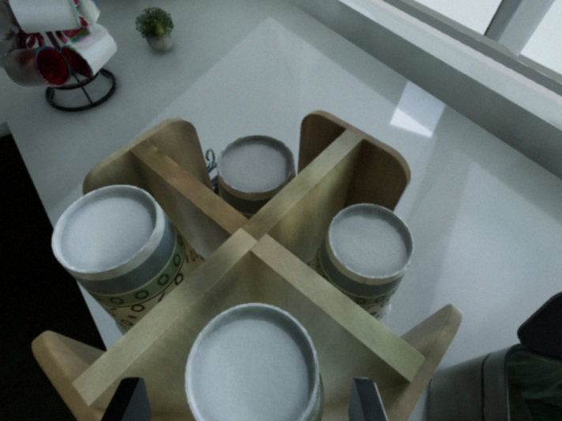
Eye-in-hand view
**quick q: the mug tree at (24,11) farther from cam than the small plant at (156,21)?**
No

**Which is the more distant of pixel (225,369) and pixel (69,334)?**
Pixel (69,334)

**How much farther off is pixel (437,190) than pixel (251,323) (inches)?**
24.3 in

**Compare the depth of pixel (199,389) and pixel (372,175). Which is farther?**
Pixel (372,175)

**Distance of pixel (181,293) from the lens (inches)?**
6.5 in

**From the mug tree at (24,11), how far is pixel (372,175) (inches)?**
33.9 in

